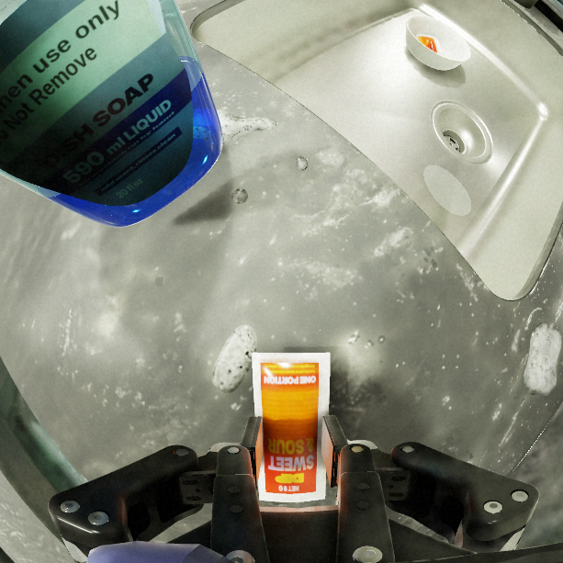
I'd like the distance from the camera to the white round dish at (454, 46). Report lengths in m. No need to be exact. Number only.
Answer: 0.31
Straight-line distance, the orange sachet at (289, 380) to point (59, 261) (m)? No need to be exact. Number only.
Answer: 0.19
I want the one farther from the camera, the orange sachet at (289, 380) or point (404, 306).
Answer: point (404, 306)
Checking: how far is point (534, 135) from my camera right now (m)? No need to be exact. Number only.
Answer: 0.32
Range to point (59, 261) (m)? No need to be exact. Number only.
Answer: 0.17
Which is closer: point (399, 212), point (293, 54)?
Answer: point (399, 212)
